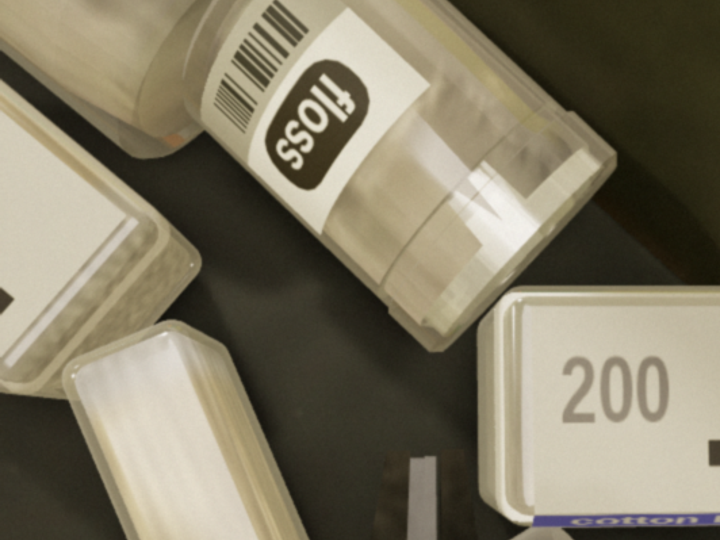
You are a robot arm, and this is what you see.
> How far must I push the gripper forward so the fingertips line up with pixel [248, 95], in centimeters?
Approximately 6.5 cm
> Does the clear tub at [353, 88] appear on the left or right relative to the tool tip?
Left
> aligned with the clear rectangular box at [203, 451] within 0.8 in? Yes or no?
No
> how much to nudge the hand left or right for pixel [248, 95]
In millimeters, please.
38 mm to the left
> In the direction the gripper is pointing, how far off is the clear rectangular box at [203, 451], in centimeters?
Approximately 2.1 cm
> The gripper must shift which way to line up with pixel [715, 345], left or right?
Right
